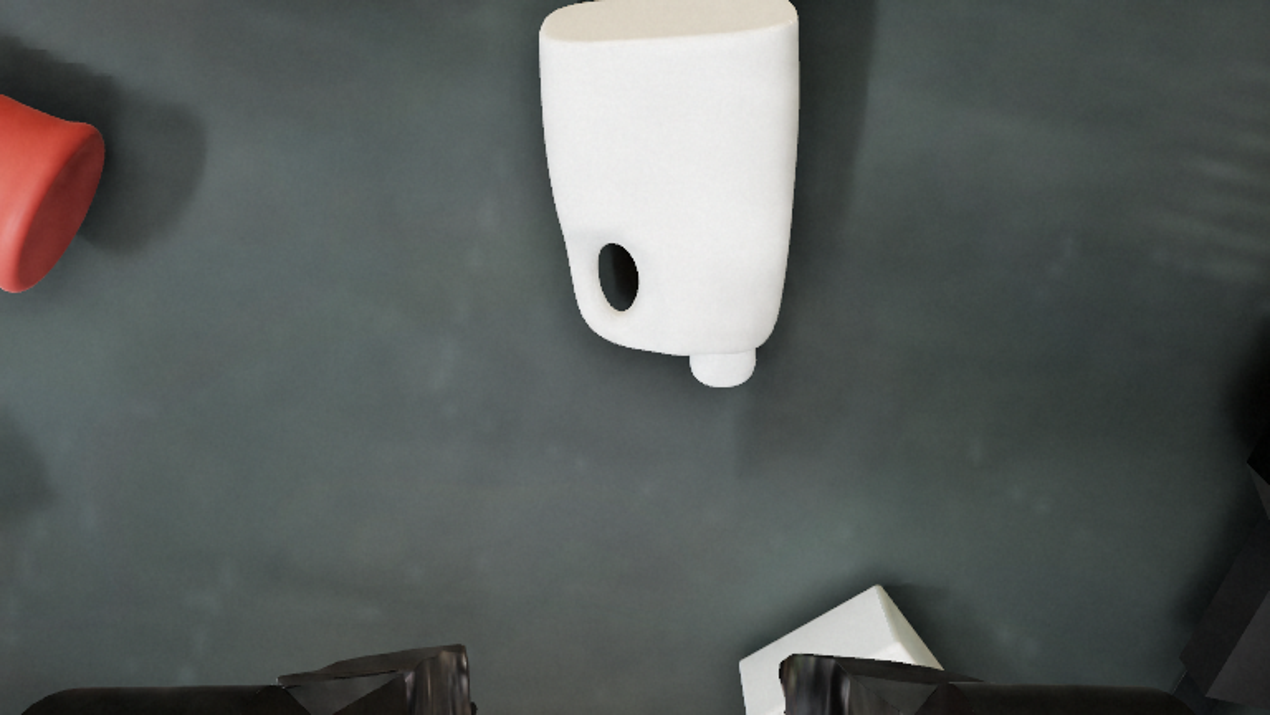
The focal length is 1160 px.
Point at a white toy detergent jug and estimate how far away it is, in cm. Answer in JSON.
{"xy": [647, 90], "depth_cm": 17.8}
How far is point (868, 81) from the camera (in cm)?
20.8
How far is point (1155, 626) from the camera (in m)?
0.259
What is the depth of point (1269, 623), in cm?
23.1
